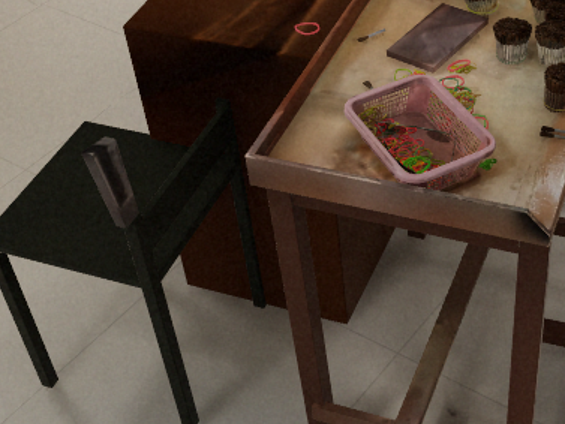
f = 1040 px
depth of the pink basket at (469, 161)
approx. 1.51m
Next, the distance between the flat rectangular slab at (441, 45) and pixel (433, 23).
approx. 0.07m
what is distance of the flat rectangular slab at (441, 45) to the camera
approx. 1.81m
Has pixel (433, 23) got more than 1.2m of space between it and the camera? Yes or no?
yes
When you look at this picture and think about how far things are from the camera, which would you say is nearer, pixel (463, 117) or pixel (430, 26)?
pixel (463, 117)
